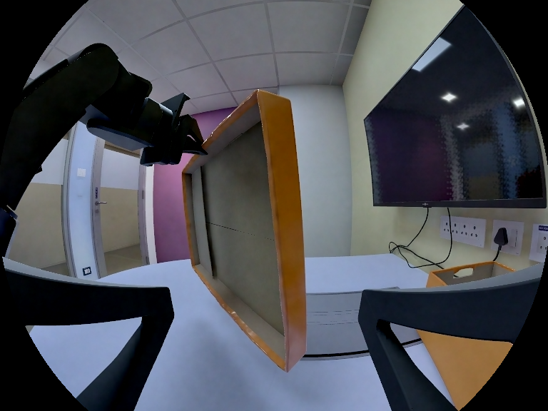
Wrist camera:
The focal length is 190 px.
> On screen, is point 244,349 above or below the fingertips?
Below.
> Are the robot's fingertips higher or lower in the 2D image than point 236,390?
Higher.
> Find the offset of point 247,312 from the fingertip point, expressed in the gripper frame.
Left 3.6 centimetres / down 12.1 centimetres / forward 18.8 centimetres.
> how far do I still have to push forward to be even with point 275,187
6.4 centimetres.
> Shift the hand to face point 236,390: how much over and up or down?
Left 5.7 centimetres / down 26.3 centimetres.
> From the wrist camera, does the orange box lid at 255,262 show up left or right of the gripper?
Left.
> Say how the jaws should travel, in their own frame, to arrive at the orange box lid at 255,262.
Left 1.8 centimetres / down 3.1 centimetres / forward 16.0 centimetres.
